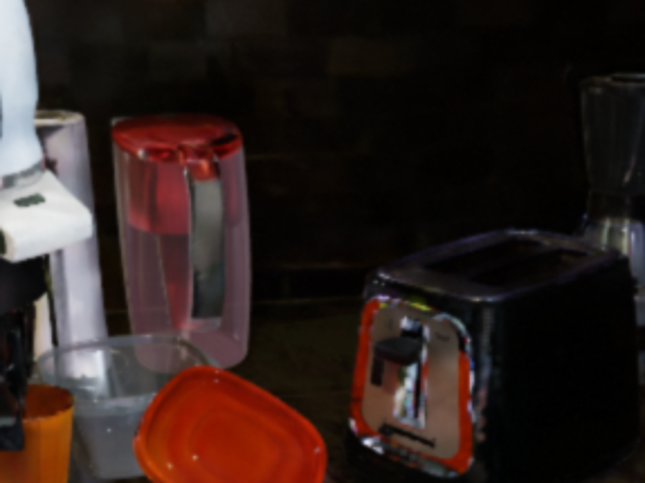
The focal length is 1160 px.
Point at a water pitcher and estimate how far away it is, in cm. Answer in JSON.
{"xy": [160, 207], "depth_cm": 119.6}
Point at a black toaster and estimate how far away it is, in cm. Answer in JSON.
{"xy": [450, 416], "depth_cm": 93.7}
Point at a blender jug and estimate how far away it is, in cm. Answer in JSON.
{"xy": [634, 158], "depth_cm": 127.6}
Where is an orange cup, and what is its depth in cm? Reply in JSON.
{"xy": [48, 421], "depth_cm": 89.3}
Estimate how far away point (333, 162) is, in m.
1.450
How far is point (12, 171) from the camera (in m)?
0.771
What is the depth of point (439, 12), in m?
1.404
